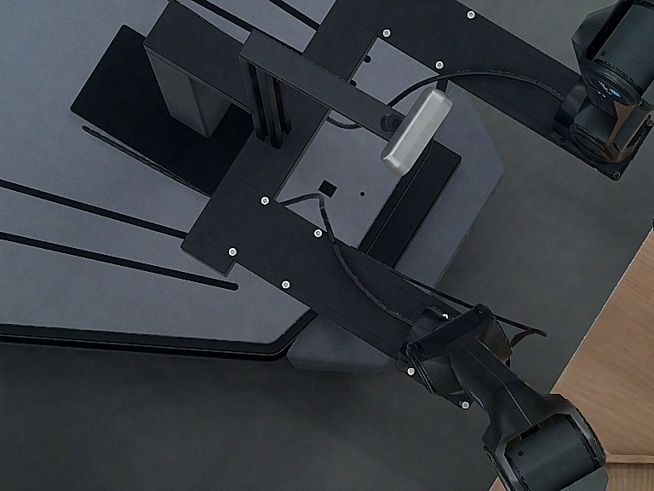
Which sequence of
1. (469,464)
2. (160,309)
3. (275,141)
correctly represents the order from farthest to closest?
1. (469,464)
2. (160,309)
3. (275,141)

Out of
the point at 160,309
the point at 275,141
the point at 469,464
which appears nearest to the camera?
the point at 275,141

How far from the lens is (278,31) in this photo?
3.40 meters

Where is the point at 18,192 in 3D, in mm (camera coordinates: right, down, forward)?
(-397, -69, 3373)

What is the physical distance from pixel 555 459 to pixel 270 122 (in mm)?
539

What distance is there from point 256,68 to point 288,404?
115.9 cm

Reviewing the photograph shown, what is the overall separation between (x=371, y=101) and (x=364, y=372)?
45.77 inches

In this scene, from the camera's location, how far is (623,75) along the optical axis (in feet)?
8.13

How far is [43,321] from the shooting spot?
3.35 m

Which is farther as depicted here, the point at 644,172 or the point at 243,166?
the point at 644,172

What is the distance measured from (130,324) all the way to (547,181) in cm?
67.3

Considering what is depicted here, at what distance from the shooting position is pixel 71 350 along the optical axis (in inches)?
143.41

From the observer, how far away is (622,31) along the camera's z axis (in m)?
2.49

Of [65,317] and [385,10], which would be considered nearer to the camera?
[385,10]

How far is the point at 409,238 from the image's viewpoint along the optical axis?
133.14 inches

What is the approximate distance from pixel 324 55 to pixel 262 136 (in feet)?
0.40

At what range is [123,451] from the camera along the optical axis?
3.62 m

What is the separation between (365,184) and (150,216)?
0.28 meters

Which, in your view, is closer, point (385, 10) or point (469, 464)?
point (385, 10)

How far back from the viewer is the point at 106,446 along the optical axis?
3.62m

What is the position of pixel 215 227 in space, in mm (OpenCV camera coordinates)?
(-124, -20, 2931)

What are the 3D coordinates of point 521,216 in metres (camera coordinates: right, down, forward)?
(0.272, -0.041, 3.661)

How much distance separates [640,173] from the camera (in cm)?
366.7
